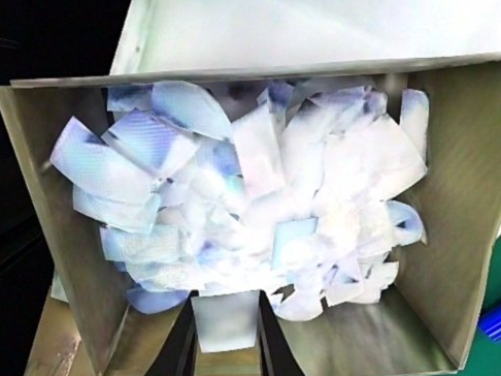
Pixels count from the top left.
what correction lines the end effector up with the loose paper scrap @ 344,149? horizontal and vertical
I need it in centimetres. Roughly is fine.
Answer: Right by 7 cm / up by 5 cm
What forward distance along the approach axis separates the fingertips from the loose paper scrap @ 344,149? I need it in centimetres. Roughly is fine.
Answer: Approximately 5 cm
